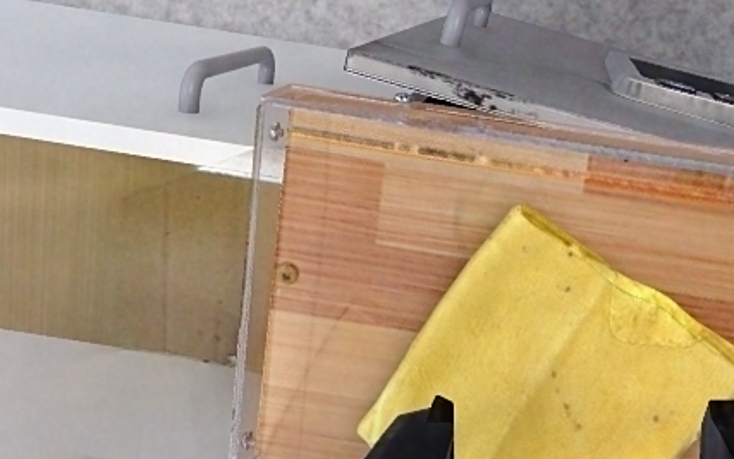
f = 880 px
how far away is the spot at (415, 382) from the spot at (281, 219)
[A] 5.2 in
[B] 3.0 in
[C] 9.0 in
B
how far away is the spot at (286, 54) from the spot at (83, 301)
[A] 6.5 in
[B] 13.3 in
B
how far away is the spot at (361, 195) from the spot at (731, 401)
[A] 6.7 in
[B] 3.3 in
A
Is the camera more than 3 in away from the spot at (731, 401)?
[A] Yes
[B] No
A
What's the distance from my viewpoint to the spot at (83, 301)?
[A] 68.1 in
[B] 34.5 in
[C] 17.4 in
C
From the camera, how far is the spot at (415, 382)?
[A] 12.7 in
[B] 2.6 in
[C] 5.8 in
A
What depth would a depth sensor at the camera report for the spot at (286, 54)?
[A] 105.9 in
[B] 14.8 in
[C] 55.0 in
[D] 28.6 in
D
